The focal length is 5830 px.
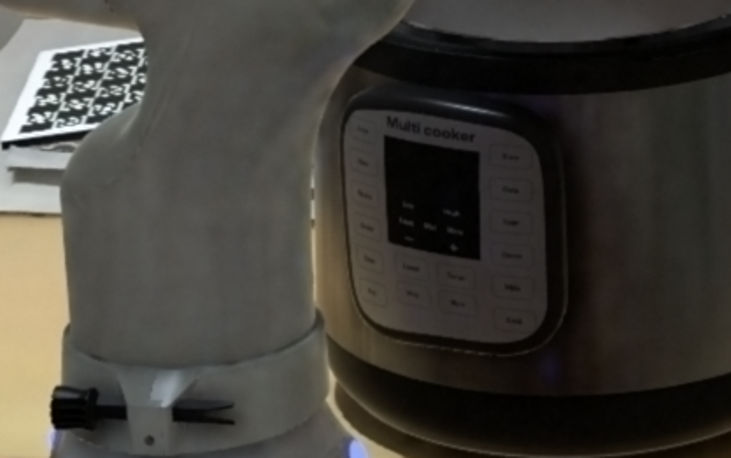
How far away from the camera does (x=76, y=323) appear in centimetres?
258.2

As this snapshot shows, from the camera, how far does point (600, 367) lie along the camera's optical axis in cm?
298.0

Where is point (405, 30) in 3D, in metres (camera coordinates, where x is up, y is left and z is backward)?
(0.102, -0.021, -2.997)

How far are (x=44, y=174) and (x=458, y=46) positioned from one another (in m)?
0.580

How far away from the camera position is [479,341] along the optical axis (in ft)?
9.795

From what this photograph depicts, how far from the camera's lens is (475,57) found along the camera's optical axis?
2.933 m

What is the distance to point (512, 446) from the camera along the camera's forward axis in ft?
9.871

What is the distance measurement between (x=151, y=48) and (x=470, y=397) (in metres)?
0.537

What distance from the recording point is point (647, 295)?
9.747 feet

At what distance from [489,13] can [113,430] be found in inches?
26.03

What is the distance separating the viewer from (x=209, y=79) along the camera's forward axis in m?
2.493

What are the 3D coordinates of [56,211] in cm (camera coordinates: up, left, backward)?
(1.0, 18.1, -341.0)

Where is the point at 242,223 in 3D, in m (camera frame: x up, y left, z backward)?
(0.002, 0.053, -2.536)

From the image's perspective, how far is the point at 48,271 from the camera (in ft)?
10.913

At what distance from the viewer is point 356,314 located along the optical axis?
3037 mm
